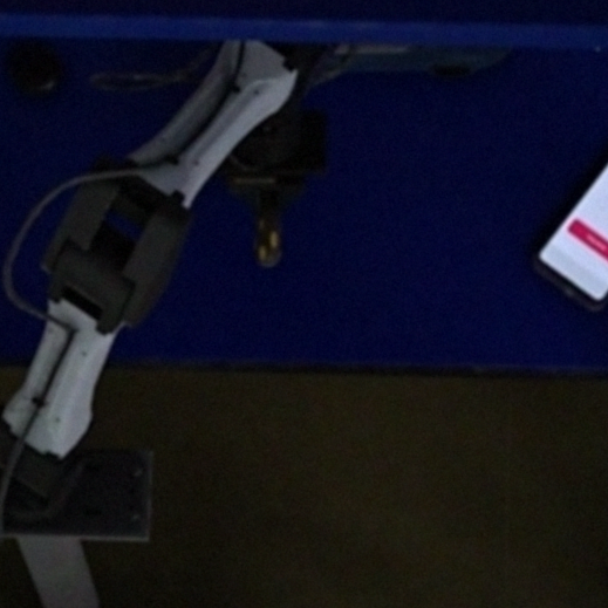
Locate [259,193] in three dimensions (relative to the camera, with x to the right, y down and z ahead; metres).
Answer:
(-0.039, -0.097, 3.857)

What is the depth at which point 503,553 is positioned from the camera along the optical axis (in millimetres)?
4621

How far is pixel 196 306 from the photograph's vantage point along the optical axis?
392.5 cm

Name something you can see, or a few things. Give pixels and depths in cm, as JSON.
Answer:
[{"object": "smartphone", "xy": [579, 259], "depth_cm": 391.8}]

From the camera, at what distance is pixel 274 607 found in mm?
4610

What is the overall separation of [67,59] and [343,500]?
829 millimetres

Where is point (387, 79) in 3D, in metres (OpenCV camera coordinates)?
(0.076, -0.205, 3.972)

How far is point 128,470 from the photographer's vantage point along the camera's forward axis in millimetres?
3863

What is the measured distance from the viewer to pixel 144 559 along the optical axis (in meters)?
4.62

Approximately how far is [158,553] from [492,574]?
35.5 cm

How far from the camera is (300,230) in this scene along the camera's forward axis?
3940 mm

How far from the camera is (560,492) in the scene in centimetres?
463.6

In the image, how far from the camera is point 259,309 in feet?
12.87
